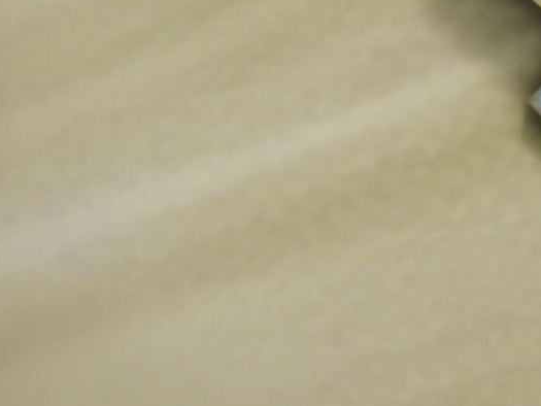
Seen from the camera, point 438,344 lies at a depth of 10.1 in.
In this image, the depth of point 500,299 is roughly 10.1 in.
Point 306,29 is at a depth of 10.1 in.
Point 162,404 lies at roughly 10.4 in from the camera.
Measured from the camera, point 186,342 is 10.3 in away.
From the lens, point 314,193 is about 10.1 in away.
